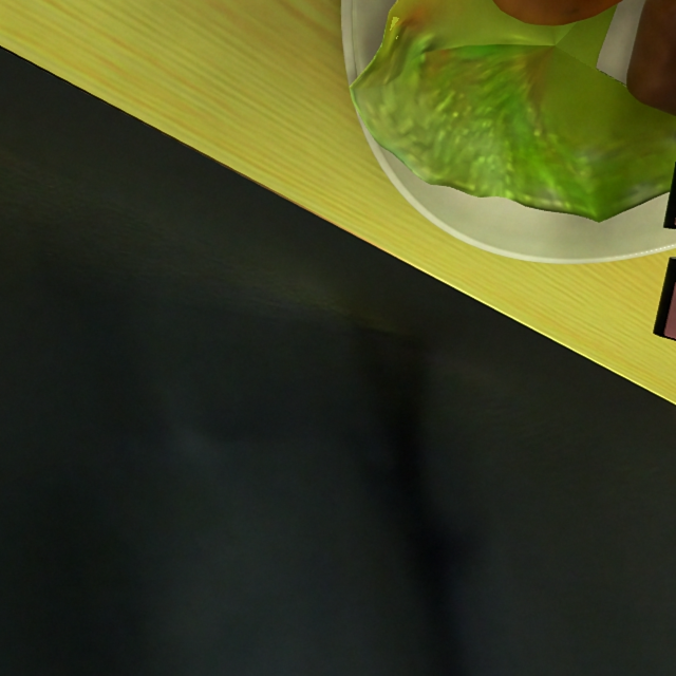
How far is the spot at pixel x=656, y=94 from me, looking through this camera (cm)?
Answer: 18.9 centimetres
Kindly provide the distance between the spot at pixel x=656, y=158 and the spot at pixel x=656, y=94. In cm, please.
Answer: 3.7 centimetres
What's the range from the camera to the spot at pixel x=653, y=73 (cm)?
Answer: 18.4 centimetres
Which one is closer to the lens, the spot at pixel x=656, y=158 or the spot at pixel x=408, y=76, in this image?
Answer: The spot at pixel x=408, y=76
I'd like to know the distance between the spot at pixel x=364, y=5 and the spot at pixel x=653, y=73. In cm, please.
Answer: 10.2 centimetres
